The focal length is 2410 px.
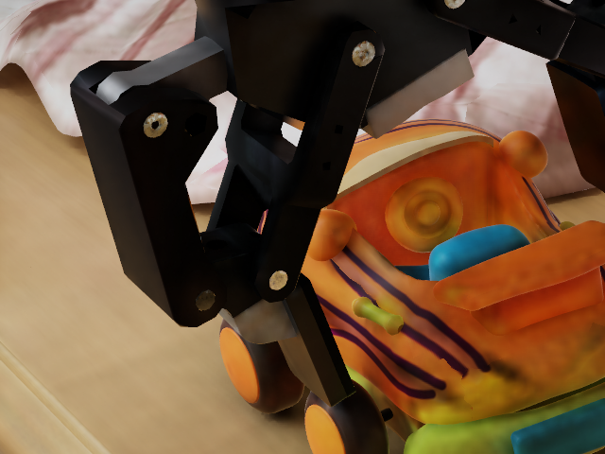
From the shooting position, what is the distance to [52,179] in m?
0.757

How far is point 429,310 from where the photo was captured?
57.8cm

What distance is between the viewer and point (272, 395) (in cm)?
62.0

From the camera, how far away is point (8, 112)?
2.629ft

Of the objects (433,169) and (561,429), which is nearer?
(561,429)

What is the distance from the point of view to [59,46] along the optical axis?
0.780 metres

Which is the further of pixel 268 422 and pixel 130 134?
pixel 268 422

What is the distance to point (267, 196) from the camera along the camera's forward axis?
0.559 m

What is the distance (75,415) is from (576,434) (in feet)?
0.463

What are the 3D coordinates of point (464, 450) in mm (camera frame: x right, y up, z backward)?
(39, -53, -574)

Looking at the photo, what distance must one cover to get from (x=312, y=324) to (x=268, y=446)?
0.207 feet

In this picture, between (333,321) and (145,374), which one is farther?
(145,374)

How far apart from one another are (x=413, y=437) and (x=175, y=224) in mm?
89

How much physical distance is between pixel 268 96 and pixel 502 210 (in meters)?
0.107

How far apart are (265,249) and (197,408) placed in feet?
0.331

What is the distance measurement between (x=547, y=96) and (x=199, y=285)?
0.203m

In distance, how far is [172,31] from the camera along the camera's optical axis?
752 mm

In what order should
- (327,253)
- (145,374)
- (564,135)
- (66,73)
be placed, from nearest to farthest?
(327,253) → (145,374) → (564,135) → (66,73)

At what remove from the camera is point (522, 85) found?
71.8 centimetres

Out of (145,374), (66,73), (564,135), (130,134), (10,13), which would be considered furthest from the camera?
(10,13)

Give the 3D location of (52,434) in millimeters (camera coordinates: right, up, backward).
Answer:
(-67, -55, -643)

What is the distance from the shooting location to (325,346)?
1.877 ft

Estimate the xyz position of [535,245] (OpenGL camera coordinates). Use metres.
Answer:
(0.056, -0.004, -0.578)
